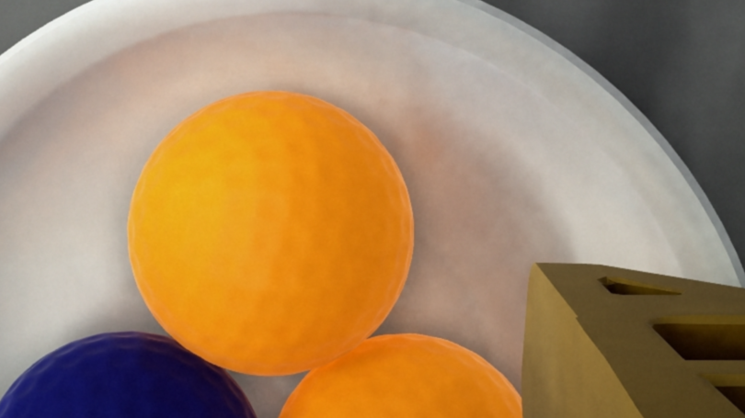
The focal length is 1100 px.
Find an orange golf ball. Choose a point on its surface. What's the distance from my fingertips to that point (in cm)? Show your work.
Where the fingertips would meet: at (244, 311), depth ≈ 9.0 cm
Orange golf ball: at (274, 229), depth ≈ 13.1 cm
Forward = object depth - fingertip depth = 13.1 - 9.0 = 4.1 cm
Right of the fingertips ≈ -0.1 cm
Down from the fingertips ≈ -0.6 cm
Total distance = √(forward² + right² + down²) = √(4.1² + (-0.1)² + (-0.6)²) = 4.1 cm
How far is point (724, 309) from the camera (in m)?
0.069
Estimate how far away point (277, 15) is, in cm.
13.2
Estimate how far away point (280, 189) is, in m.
0.132
